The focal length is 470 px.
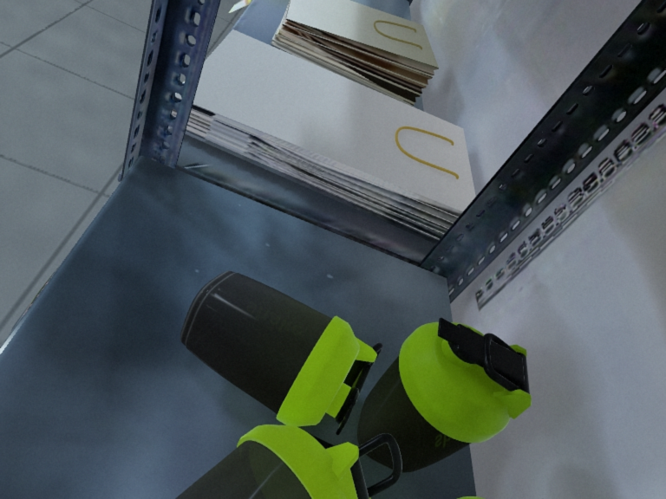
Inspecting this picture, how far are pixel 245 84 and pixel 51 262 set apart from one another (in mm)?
1036

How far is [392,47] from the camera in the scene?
2.784ft

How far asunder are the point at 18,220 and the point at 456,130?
4.219 feet

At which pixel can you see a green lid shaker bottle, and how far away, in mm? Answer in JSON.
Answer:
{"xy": [250, 317], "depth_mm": 329}

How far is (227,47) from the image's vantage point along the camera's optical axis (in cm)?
65.1

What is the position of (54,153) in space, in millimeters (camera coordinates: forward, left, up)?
(1607, 947, 326)

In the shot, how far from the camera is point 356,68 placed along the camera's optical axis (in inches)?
33.08

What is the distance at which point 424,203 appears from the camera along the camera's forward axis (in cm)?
57.5

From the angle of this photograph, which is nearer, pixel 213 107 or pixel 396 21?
pixel 213 107

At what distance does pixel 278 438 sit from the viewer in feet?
0.89

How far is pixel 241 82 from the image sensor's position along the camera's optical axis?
59.7 cm

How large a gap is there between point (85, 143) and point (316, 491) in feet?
5.81

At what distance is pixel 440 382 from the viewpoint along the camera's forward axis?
0.30 m

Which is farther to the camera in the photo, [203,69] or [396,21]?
[396,21]

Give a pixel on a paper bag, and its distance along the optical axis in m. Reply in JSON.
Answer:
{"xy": [387, 84], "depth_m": 0.857}

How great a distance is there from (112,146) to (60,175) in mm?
249

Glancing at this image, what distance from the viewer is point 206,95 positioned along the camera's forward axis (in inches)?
21.51

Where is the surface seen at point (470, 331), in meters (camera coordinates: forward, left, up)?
(0.317, -0.092, -0.055)

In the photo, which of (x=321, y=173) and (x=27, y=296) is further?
(x=27, y=296)
